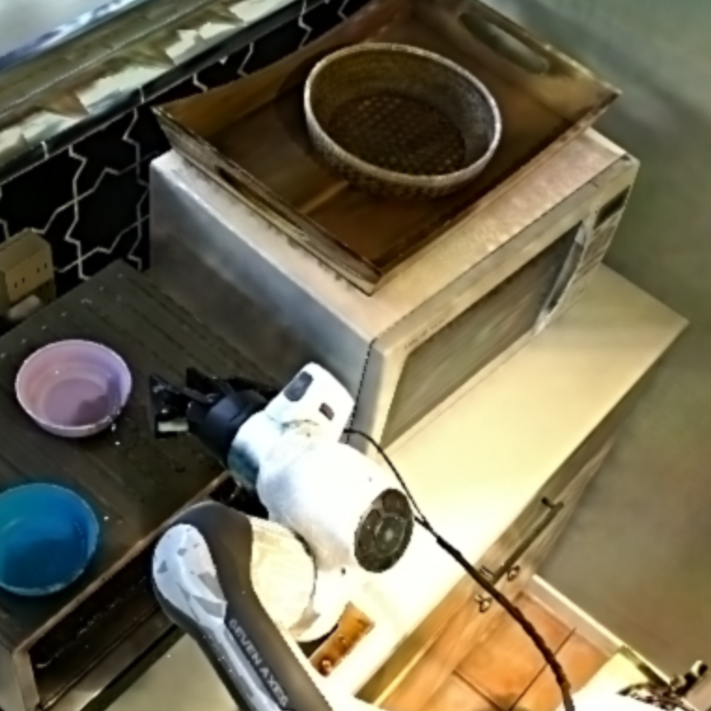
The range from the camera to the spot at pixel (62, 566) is 1.07 m.
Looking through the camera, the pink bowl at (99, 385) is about 1.22 m away.
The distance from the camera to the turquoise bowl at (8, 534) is 1.09 m.
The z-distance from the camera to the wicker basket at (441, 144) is 1.46 m.
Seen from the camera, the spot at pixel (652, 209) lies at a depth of 1.70 m.
